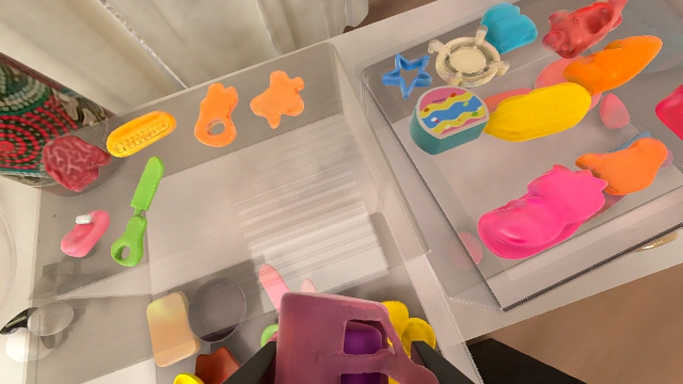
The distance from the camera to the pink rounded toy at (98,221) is 22 centimetres.
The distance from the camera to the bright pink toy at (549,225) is 17 centimetres.
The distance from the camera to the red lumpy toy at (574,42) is 22 centimetres.
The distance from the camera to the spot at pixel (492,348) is 74 centimetres.
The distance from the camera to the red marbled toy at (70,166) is 24 centimetres.
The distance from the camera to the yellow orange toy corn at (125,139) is 25 centimetres.
